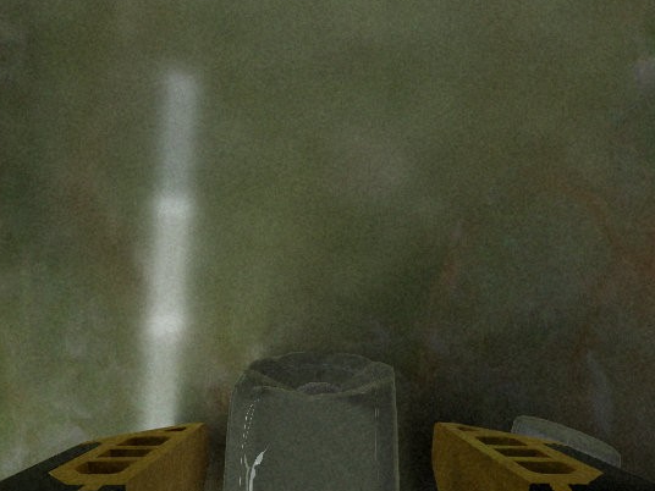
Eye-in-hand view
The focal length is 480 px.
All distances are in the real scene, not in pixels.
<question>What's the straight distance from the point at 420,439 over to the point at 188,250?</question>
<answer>11.0cm</answer>
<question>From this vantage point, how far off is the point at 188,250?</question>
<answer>18.1cm</answer>
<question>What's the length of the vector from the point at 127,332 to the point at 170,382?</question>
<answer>2.6cm</answer>
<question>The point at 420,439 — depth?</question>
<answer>17.6cm</answer>
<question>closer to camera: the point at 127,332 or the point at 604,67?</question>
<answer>The point at 604,67</answer>
